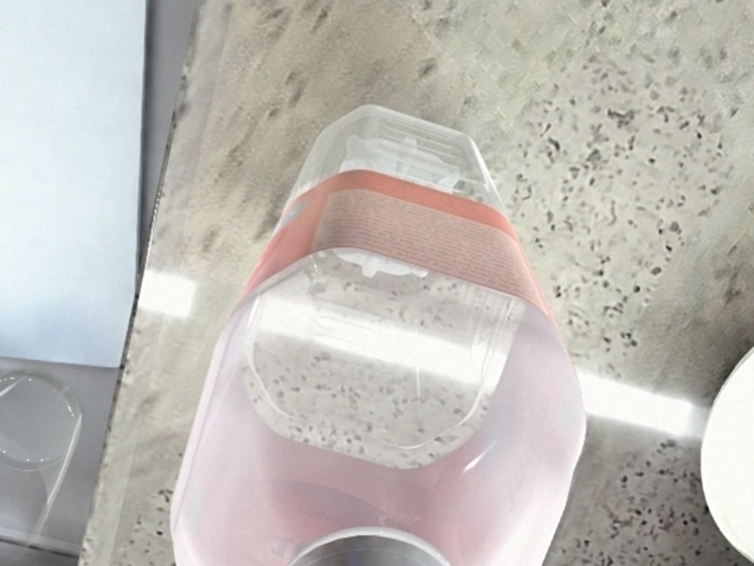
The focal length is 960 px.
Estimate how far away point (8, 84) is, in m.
0.56
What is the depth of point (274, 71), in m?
0.41
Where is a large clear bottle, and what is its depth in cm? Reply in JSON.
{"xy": [400, 251], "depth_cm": 20.0}
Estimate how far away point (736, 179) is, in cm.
42.7
